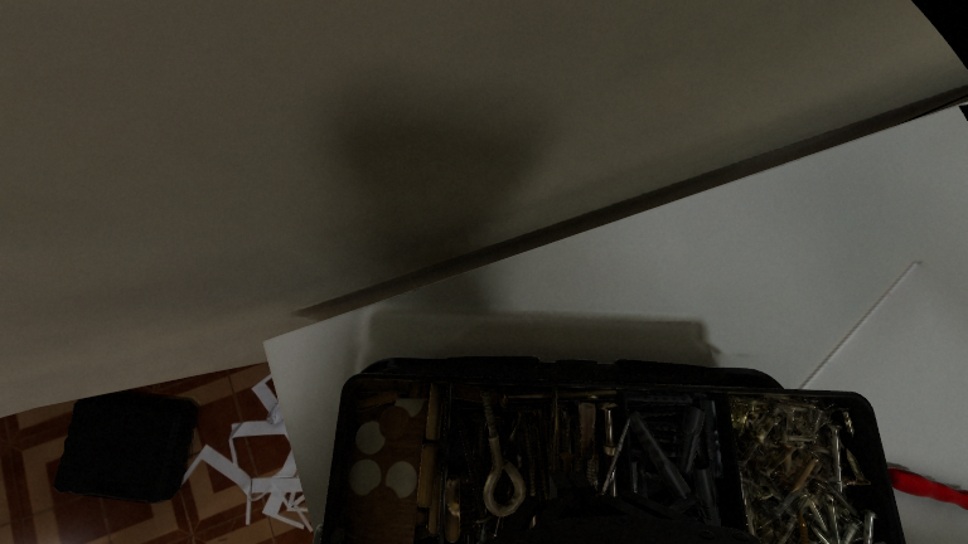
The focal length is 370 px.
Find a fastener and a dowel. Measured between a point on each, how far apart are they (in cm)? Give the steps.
Fastener: at (524, 446), depth ≈ 20.1 cm
Dowel: at (435, 408), depth ≈ 20.6 cm
Offset across the image ≈ 5.3 cm
Depth offset = 20.6 - 20.1 = 0.5 cm
Straight-line distance = √(offset across the image² + depth offset²) = √(5.3² + 0.5²) = 5.3 cm
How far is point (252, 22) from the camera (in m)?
0.084
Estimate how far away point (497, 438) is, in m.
0.195
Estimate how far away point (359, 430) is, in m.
0.205
